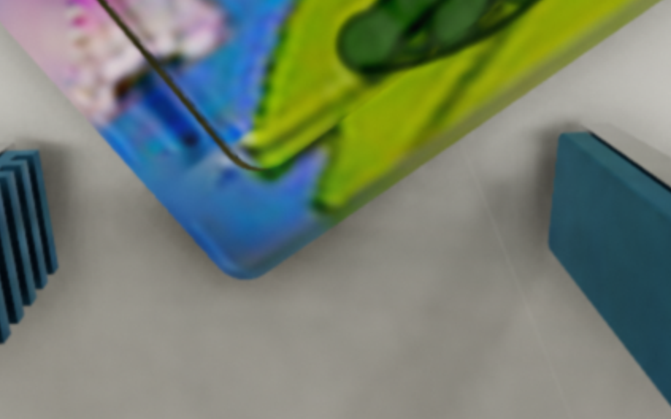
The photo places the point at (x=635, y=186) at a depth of 2.7 inches.
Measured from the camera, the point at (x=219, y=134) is 3.5 inches away.
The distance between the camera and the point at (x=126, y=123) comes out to 3.5 inches.
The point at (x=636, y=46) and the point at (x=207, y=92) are 2.2 inches apart.
